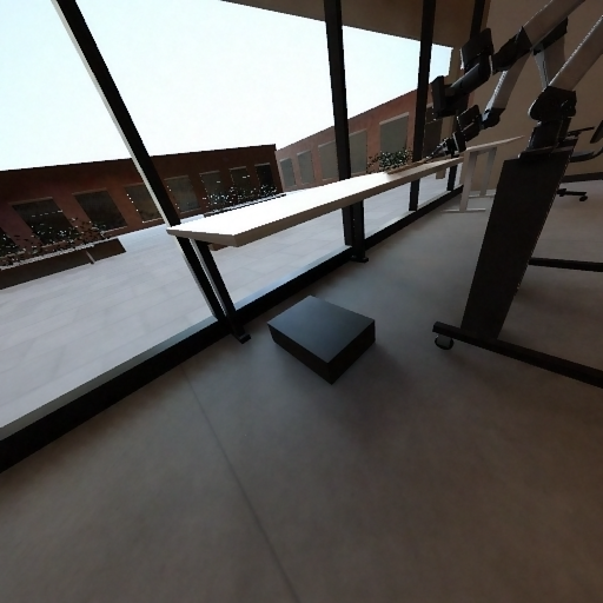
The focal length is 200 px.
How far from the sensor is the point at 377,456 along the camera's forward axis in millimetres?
674

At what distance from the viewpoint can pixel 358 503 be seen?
589 mm

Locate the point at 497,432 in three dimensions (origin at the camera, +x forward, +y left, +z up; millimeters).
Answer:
(665, -645, -432)

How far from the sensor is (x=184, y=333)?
4.249 ft

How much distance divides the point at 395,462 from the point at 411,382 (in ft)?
1.071

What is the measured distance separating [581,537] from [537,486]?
91mm

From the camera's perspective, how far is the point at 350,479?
0.637 m

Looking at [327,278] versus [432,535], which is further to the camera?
[327,278]

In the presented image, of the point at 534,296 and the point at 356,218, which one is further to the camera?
the point at 356,218

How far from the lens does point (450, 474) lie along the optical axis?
0.604 metres

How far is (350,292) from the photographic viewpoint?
1598mm

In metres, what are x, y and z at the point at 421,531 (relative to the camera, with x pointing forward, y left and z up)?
(0.523, -0.309, -0.595)

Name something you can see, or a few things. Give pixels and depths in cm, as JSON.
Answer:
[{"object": "black case", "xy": [340, 344], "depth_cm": 93.3}]

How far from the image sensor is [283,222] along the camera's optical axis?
525 mm

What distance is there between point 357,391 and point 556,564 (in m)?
0.572

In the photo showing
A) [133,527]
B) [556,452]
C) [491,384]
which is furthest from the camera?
[491,384]

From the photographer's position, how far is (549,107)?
1.902 feet

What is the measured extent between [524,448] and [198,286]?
5.251 feet
